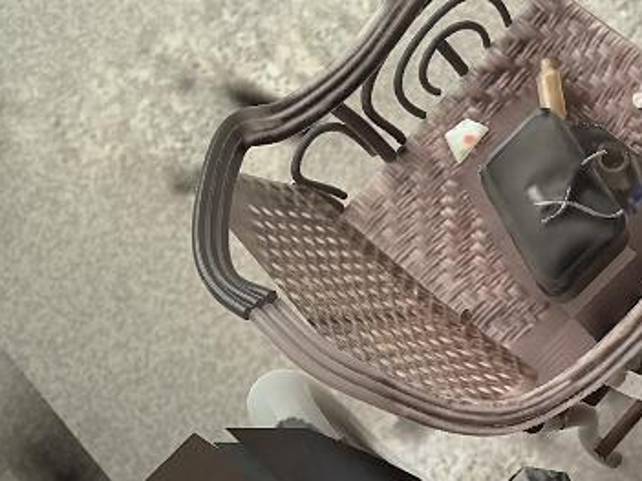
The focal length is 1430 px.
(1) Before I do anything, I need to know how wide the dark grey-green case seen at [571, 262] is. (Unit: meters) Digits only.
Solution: 0.23
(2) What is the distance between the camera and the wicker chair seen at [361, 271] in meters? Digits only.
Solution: 1.93
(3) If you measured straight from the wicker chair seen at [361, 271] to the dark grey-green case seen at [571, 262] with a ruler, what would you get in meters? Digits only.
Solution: 0.29
